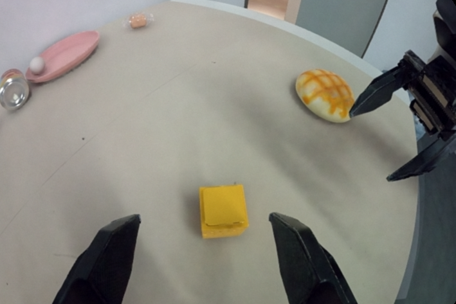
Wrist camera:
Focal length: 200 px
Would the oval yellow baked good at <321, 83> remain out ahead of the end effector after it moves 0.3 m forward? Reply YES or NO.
NO
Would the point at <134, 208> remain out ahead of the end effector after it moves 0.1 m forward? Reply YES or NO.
NO
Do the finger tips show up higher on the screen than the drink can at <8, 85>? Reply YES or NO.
NO
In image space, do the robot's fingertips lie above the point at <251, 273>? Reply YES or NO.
YES
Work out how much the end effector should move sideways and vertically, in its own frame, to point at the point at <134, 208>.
0.070 m to the left / 0.044 m down
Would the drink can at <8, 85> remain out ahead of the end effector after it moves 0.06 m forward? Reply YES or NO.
YES
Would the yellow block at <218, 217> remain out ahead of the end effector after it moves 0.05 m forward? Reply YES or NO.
NO
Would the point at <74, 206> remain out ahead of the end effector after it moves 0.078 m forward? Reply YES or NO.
NO
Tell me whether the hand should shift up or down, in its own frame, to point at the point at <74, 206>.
down
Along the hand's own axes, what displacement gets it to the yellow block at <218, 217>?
0.005 m to the right / 0.020 m down / 0.020 m forward
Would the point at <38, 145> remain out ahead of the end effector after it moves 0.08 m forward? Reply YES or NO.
YES
